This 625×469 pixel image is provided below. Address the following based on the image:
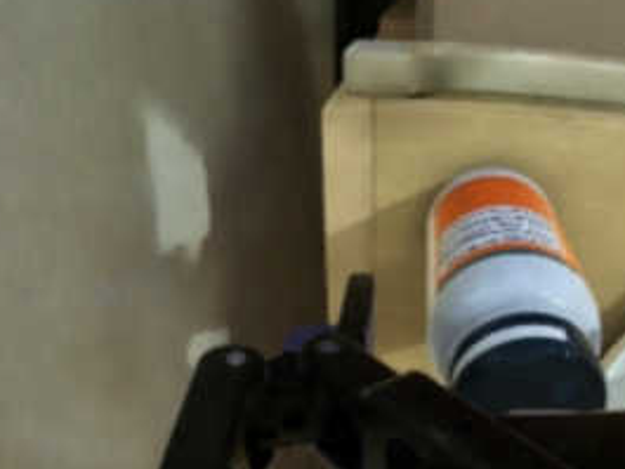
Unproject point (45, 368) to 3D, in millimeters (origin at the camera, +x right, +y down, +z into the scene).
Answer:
(-100, 48, 191)

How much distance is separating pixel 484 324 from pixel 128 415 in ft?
0.624

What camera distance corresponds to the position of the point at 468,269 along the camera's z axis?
145 millimetres

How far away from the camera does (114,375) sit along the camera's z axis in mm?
241

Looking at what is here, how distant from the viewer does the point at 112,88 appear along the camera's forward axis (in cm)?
23.1

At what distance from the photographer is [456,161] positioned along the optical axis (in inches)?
8.14

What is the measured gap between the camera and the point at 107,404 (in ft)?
0.766

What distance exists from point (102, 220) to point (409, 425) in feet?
0.608

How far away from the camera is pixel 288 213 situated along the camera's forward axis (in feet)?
1.878

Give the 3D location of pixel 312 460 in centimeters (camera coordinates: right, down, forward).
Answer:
(-0.6, 31.1, 73.7)

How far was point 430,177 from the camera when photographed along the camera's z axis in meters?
0.212

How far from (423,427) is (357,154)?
0.465ft

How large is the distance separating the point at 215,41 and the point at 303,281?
361 millimetres

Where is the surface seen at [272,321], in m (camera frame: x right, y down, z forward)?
(-0.038, 0.081, 0.521)

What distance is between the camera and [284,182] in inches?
21.52

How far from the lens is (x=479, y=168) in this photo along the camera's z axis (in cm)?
20.6

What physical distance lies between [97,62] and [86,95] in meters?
0.016

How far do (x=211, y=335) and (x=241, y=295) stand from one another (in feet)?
0.224
